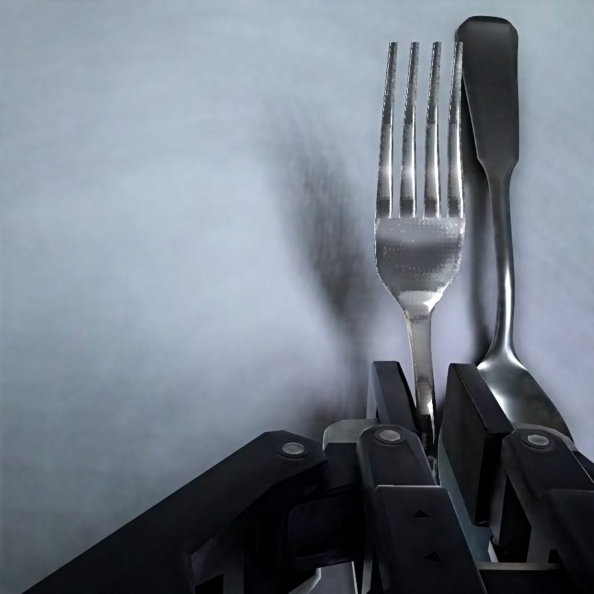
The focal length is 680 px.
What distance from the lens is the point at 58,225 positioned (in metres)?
0.212

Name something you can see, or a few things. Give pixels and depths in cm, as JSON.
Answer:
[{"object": "silver spoon", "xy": [501, 151], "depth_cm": 21.3}, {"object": "fork", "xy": [435, 257], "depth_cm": 17.5}]

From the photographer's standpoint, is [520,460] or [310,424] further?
[310,424]

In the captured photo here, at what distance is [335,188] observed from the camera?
8.61 inches

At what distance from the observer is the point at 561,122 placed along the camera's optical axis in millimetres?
227

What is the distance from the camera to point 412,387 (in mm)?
202

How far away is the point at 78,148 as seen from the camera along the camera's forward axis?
8.65 inches

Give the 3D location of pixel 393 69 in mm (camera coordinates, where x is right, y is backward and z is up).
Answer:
(24, -166, 55)

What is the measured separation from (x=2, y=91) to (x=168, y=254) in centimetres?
8.0

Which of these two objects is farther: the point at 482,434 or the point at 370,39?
the point at 370,39

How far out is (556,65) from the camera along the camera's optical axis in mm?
233

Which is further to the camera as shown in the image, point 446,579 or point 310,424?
point 310,424

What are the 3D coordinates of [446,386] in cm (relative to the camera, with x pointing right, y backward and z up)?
(3.7, -17.0, -2.2)

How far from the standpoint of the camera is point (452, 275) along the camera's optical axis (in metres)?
0.176

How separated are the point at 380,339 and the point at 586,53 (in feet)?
0.411

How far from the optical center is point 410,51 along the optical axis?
16.4 cm

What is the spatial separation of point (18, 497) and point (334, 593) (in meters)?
0.092

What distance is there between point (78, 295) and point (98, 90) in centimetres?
7.1
